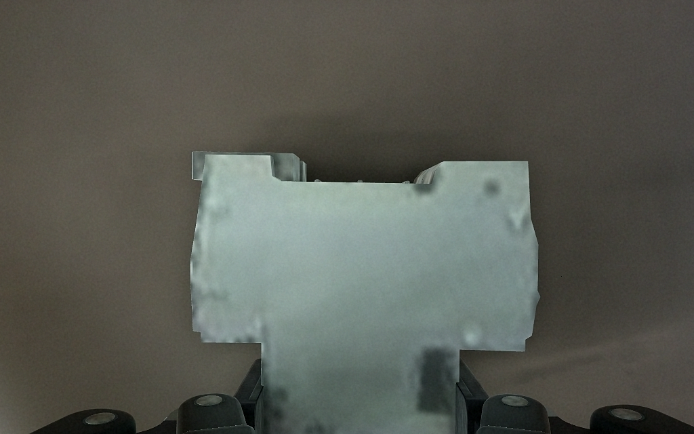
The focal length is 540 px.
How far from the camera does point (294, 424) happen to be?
0.404ft

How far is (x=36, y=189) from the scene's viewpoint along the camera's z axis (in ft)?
0.533

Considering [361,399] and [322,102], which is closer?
[361,399]

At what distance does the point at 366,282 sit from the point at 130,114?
0.093 metres

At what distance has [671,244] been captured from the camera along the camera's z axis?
162 mm

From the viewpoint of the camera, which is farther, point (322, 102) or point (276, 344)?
point (322, 102)

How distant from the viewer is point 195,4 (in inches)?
6.37

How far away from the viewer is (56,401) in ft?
0.538

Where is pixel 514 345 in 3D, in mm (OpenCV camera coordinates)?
(38, 29, 122)

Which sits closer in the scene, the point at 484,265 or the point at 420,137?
the point at 484,265

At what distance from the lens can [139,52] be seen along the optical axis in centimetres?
16.2

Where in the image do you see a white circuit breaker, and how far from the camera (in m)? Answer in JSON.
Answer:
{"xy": [361, 293], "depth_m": 0.122}

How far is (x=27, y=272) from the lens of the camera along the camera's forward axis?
0.163m

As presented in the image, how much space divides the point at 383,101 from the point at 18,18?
112 mm

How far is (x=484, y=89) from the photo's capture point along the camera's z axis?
0.161 m

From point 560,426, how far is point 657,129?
0.101 m

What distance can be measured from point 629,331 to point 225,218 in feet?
0.409

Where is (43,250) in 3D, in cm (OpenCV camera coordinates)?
(-9.1, 1.0, 16.3)
